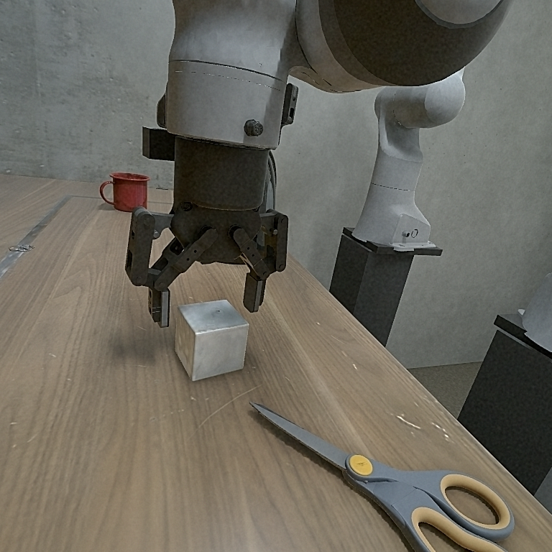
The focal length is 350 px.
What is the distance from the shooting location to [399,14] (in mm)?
161

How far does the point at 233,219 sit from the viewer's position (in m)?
0.300

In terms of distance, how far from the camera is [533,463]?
48.2cm

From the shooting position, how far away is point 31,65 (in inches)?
37.57

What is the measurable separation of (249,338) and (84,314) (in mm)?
192

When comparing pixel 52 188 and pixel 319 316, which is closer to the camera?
pixel 319 316

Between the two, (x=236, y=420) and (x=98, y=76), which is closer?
(x=236, y=420)

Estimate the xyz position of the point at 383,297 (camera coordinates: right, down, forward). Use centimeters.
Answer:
(28.7, 5.8, 92.1)

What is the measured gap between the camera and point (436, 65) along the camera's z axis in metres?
0.182

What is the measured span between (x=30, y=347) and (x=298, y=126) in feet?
3.739

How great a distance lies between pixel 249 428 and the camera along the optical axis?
0.282 meters

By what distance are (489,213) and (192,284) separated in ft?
5.525

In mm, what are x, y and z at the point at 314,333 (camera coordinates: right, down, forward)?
(49, 73, 436)

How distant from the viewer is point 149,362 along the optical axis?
0.338 meters

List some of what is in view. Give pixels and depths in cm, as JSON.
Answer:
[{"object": "red cup", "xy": [131, 185], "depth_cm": 81.4}, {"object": "block", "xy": [201, 343], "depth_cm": 30.9}, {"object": "scissors", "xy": [394, 495], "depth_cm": 23.0}]

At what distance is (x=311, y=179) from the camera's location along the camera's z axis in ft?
4.377

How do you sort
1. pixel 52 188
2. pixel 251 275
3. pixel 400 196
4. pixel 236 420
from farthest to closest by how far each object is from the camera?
1. pixel 52 188
2. pixel 400 196
3. pixel 251 275
4. pixel 236 420

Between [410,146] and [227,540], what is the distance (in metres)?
0.835
